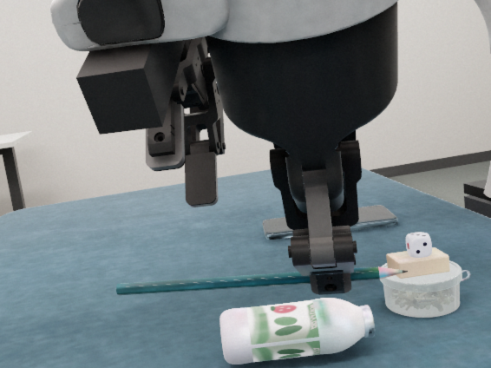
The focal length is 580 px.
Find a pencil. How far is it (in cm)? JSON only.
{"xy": [255, 279], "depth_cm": 33.5}
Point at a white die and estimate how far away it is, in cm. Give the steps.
Location: (416, 241)
Edge pixels: (405, 244), (431, 244)
Size in pixels = 431 − 405 = 26 px
Physical size ≈ 2.0 cm
Depth = focal length × physical size ÷ size in pixels = 580 × 2.0 ÷ 26 = 44.6 cm
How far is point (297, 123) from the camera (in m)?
0.217
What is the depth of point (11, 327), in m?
0.550
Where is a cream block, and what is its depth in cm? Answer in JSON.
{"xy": [428, 265], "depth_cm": 46.4}
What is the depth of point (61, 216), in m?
1.016
